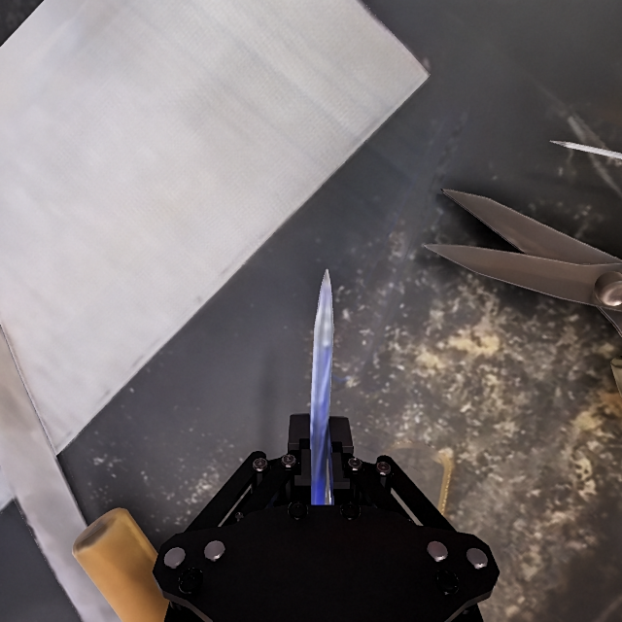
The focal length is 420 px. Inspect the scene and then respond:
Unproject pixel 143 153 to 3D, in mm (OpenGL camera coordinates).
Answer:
(-82, 77, -205)

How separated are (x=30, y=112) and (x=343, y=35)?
0.155 metres

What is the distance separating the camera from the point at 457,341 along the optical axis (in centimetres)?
21.7

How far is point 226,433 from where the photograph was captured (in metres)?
0.235

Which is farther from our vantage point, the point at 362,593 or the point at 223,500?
the point at 223,500

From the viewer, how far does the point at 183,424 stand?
0.769ft

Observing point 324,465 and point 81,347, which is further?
point 81,347

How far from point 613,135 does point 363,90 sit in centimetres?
11.2

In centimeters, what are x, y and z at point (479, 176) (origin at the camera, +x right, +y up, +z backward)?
(7.9, 6.3, -19.6)

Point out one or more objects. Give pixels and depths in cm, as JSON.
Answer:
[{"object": "scissors", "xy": [593, 274], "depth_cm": 18.4}]

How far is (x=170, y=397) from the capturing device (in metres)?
0.232

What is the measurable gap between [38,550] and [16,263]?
176 mm

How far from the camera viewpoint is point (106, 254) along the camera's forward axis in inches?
8.50

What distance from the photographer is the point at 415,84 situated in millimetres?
189

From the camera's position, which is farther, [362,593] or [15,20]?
[15,20]

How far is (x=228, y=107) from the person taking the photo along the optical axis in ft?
0.649

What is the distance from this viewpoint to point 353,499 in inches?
5.41

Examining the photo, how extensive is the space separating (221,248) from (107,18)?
11.6 centimetres
